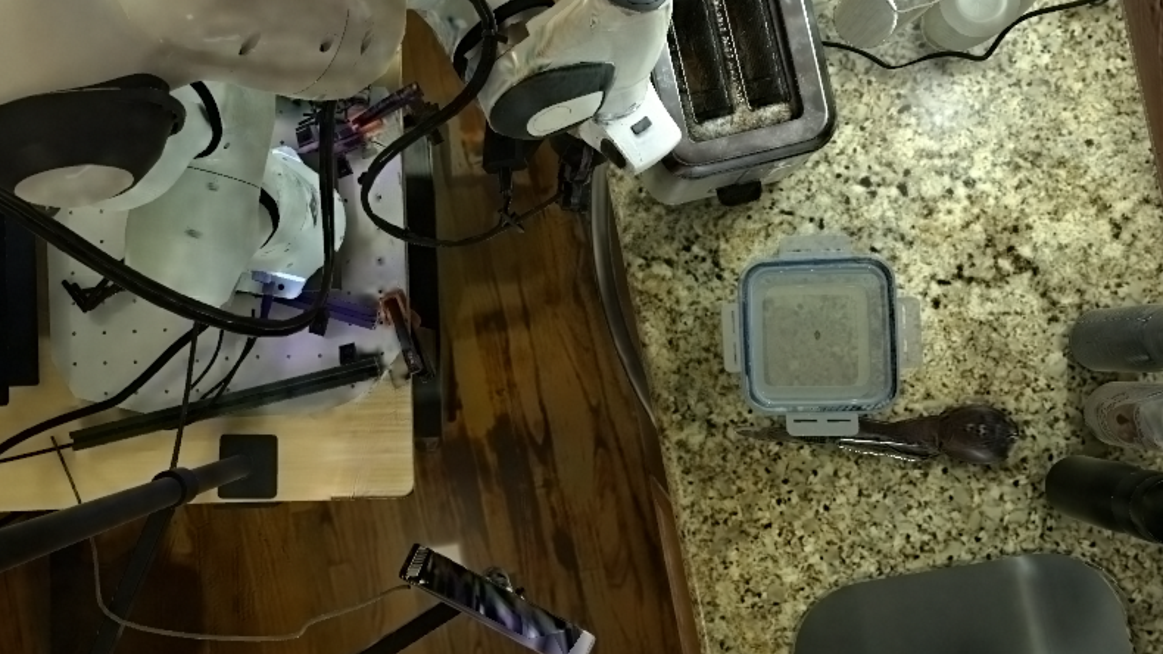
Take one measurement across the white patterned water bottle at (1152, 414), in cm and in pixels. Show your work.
True size ≈ 7.0 cm
Opposite edges: (1149, 450), (1155, 383)
Size in the image = √((1155 - 1149)² + (450 - 383)²) = 67 px
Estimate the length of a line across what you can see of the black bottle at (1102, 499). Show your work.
True size ≈ 7.1 cm
Opposite edges: (1097, 527), (1111, 461)
Size in the image = √((1111 - 1097)² + (527 - 461)²) = 67 px
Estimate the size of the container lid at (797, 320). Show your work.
True size ≈ 21.2 cm
Opposite edges: (737, 280), (899, 388)
Size in the image = √((899 - 737)² + (388 - 280)²) = 195 px
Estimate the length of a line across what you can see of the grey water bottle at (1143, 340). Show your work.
True size ≈ 7.2 cm
Opposite edges: (1143, 303), (1143, 372)
Size in the image = 372 - 303 = 69 px
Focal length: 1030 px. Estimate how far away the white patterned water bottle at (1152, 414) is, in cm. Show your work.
Depth = focal length × true size / size in the image = 1030 × 7.0 / 67 = 107.6 cm
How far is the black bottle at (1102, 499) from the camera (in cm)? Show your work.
Depth = focal length × true size / size in the image = 1030 × 7.1 / 67 = 109.1 cm
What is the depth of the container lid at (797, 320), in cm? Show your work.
Depth = focal length × true size / size in the image = 1030 × 21.2 / 195 = 112.0 cm
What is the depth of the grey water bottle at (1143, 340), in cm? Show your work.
Depth = focal length × true size / size in the image = 1030 × 7.2 / 69 = 107.5 cm
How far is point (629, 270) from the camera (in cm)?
124.5
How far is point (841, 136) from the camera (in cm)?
122.2
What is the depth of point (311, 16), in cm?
62.0
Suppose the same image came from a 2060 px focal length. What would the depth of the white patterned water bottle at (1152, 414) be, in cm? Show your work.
Depth = focal length × true size / size in the image = 2060 × 7.0 / 67 = 215.2 cm
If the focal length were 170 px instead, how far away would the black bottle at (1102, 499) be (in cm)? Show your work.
Depth = focal length × true size / size in the image = 170 × 7.1 / 67 = 18.0 cm
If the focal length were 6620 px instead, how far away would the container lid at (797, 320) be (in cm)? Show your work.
Depth = focal length × true size / size in the image = 6620 × 21.2 / 195 = 719.7 cm
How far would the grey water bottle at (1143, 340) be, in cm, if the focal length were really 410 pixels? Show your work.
Depth = focal length × true size / size in the image = 410 × 7.2 / 69 = 42.8 cm
